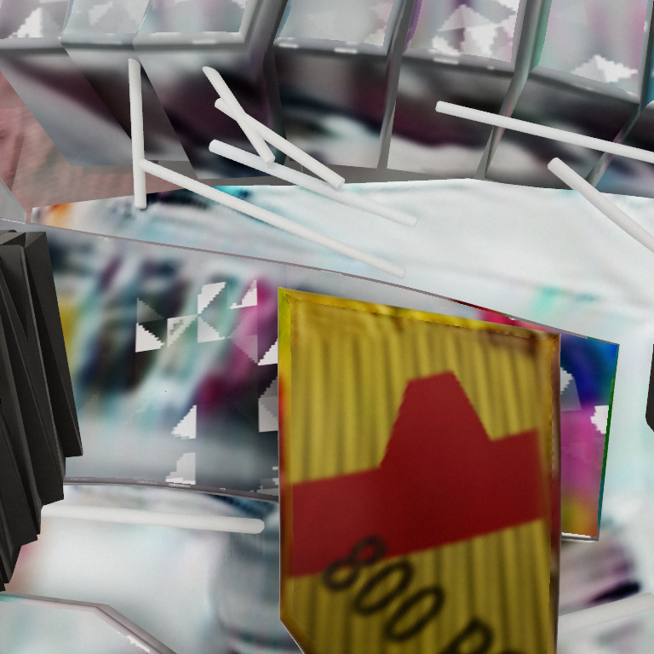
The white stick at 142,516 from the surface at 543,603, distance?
The Euclidean distance from the white stick at 142,516 to the surface at 543,603 measures 8.6 centimeters.

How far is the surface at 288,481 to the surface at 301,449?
distance from the surface at 288,481 to the surface at 301,449 is roughly 0.7 centimeters

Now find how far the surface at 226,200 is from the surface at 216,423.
From the surface at 216,423 to the surface at 226,200 it is 5.6 centimeters.

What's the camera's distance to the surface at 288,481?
In this image, the depth of the surface at 288,481 is roughly 13.6 centimeters.

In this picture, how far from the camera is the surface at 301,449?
Along the camera's viewing axis, the surface at 301,449 is 13.7 centimeters out.

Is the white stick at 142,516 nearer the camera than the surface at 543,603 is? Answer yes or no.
no

